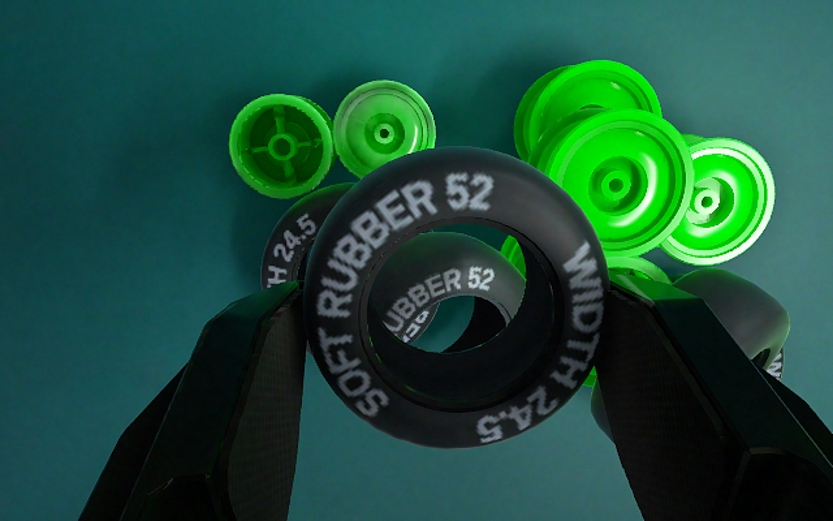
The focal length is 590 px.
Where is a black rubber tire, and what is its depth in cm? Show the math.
Pixel: (513, 196)
Edge pixels: (438, 449), (472, 147)
Apparent size = sqrt((472 - 438)^2 + (449 - 147)^2) = 304 px
True size ≈ 4.8 cm
Depth = focal length * true size / apparent size = 590 * 4.8 / 304 = 9.3 cm
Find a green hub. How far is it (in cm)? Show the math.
Pixel: (279, 136)
Edge pixels: (283, 93), (283, 199)
Apparent size = 199 - 93 = 106 px
True size ≈ 2.7 cm
Depth = focal length * true size / apparent size = 590 * 2.7 / 106 = 15.0 cm
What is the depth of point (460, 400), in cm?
9.5
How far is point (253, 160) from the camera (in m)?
0.162
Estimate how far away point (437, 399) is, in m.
0.095
